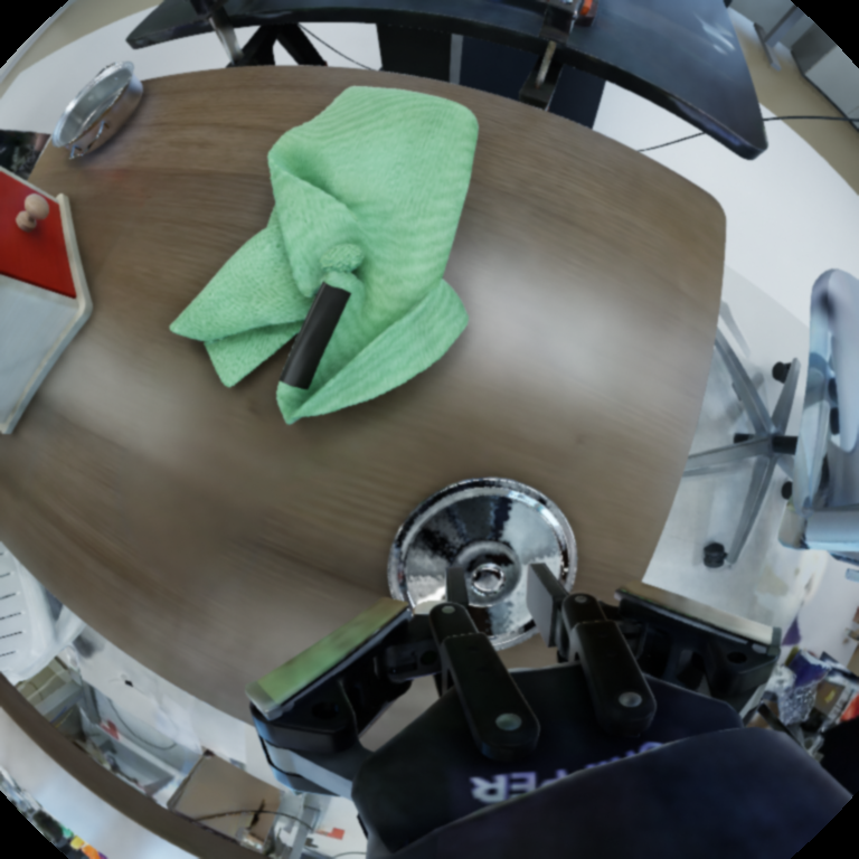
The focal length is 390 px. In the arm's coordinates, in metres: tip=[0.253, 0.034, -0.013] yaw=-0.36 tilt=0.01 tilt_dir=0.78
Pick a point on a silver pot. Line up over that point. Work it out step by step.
Silver pot: pixel (112, 128)
Going straight down, the gripper lands at: (489, 573)
Gap right in the picture ≈ -0.286 m
Gap up in the picture ≈ 0.323 m
Picture right, in the arm's axes = (cos(yaw), sin(yaw)) = (cos(-0.36), sin(-0.36)) = (0.936, -0.352)
Picture up, in the arm's axes = (-sin(yaw), cos(yaw)) = (0.352, 0.936)
Move = gap right × picture right + gap up × picture up = -0.286 × (0.936, -0.352) + 0.323 × (0.352, 0.936) = (-0.154, 0.403) m
Goal = tip + move = (0.253, 0.034) + (-0.154, 0.403) = (0.099, 0.437) m
Length of the move = √((-0.154)² + 0.403²) = 0.431 m
Lined up before the move (within 0.02 m)? 0.431 ≥ 0.02, so no
